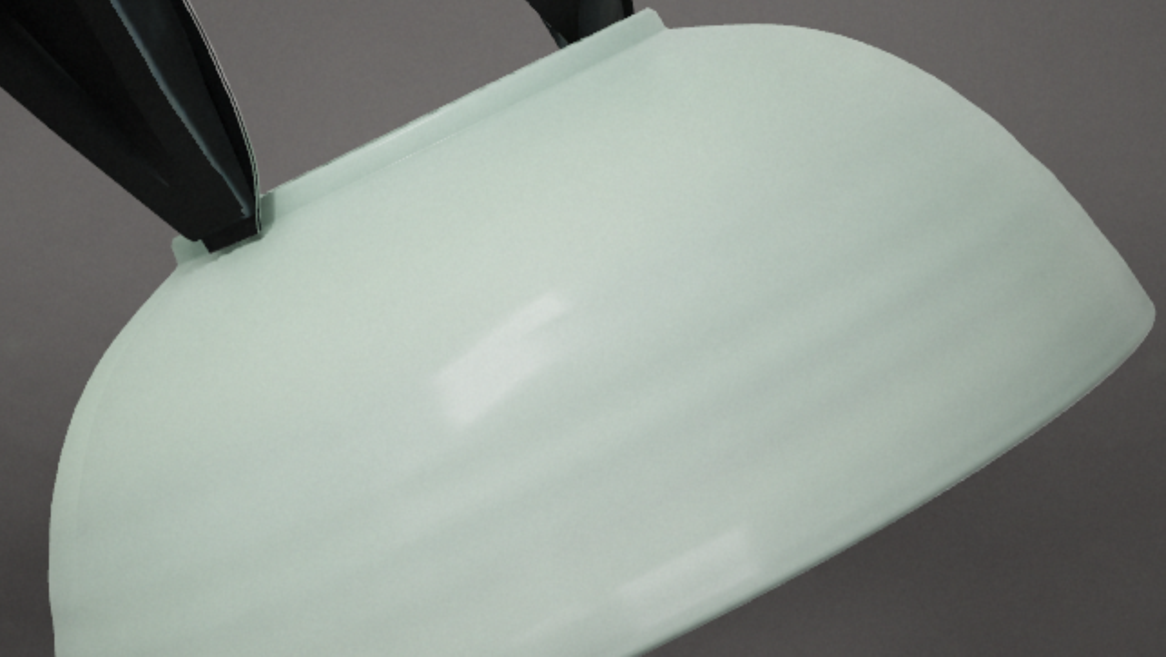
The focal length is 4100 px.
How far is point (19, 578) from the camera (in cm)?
67.6
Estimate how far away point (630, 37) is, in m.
0.457
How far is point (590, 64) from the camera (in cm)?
45.0
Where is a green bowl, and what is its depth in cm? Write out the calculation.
Position in the image: (276, 431)
Edges: (52, 618), (1022, 147)
Size in pixels = √((1022 − 52)² + (618 − 147)²) = 1078 px
Actual size ≈ 11.8 cm
Distance from the camera = focal length × actual size ÷ size in pixels = 4100 × 11.8 ÷ 1078 = 44.9 cm
